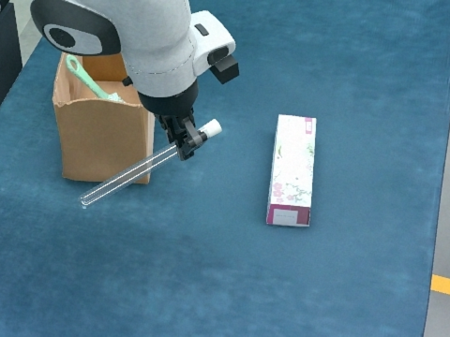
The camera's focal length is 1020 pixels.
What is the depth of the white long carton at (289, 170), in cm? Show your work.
True span ~ 6.1 cm
Opposite edges: (271, 169), (313, 172)
Span in pixels = sqrt((313 - 271)**2 + (172 - 169)**2) = 42 px
Depth = focal length * true span / span in pixels = 1020 * 6.1 / 42 = 148.1 cm
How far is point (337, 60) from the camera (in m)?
1.76
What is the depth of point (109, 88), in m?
1.68
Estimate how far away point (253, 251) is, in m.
1.46
